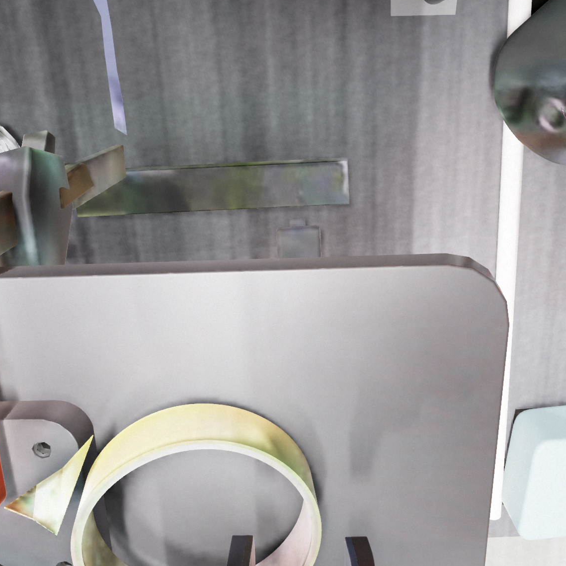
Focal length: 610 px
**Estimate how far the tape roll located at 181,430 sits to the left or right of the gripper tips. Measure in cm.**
Left by 3.7 cm.

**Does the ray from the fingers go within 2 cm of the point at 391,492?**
No.

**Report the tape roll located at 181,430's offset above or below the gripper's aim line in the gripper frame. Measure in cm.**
Up by 4.2 cm.

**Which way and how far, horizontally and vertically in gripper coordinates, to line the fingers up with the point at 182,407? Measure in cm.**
Left by 3.9 cm and up by 4.6 cm.

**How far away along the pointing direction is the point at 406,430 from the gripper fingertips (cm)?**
3.0 cm.

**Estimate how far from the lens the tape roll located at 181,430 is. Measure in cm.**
19.1 cm.

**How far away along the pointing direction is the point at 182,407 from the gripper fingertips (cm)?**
1.9 cm.

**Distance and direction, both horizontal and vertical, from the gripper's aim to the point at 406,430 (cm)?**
Right by 3.9 cm and up by 3.4 cm.

